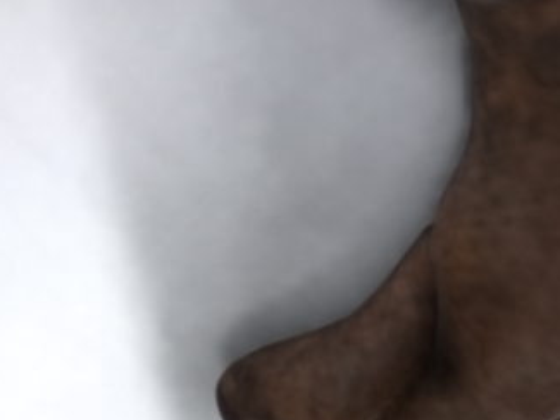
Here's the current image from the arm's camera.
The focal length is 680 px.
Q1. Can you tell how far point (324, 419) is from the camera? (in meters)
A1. 0.178 m

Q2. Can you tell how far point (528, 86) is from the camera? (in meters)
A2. 0.130 m

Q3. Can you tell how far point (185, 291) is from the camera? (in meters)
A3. 0.197 m

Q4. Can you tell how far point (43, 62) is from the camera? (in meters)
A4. 0.162 m

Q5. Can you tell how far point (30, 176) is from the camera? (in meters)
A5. 0.176 m

